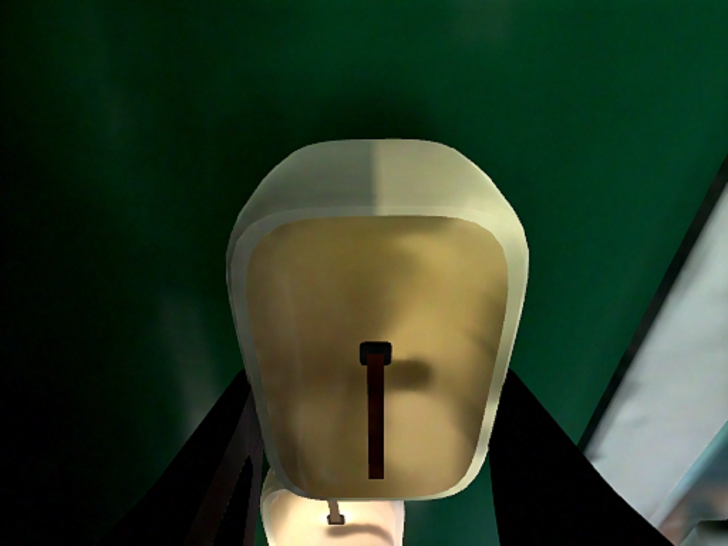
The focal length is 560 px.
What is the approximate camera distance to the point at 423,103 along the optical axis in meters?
0.111

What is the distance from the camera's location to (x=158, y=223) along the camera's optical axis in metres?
0.130

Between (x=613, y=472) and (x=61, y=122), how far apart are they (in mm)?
190

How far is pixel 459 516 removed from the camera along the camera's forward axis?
8.65 inches

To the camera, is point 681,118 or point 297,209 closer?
point 297,209

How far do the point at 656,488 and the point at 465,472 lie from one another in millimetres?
119

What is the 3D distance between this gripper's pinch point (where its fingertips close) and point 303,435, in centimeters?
2.0

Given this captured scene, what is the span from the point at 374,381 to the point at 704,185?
0.276 feet

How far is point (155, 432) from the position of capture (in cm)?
18.4

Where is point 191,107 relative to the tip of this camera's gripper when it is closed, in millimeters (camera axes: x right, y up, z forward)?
(-37, 55, 4)

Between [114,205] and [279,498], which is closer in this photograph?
[114,205]

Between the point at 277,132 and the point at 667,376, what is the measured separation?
4.88 inches

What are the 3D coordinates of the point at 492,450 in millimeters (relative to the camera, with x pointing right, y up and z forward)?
(24, -33, 104)

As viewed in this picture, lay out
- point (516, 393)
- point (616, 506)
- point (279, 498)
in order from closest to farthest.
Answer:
point (616, 506), point (516, 393), point (279, 498)

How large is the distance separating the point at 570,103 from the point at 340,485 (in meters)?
0.092

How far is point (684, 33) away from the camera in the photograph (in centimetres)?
10.2

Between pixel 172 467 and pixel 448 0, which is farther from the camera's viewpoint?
pixel 448 0

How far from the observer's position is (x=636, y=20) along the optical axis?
100 mm

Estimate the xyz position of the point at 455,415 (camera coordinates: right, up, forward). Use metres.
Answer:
(0.018, -0.028, 0.111)

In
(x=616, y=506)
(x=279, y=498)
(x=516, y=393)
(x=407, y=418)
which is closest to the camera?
(x=616, y=506)

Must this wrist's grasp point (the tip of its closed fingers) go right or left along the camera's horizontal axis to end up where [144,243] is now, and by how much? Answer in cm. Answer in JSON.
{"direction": "left", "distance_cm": 5.5}

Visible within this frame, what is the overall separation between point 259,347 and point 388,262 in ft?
0.083

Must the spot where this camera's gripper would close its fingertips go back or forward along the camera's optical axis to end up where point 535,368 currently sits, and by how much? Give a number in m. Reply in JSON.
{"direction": "forward", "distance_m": 0.054}

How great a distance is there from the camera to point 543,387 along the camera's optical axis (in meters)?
0.168

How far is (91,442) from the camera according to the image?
188mm

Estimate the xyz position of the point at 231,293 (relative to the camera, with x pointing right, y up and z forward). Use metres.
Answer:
(-0.019, -0.003, 0.082)

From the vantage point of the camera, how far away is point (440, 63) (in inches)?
4.15
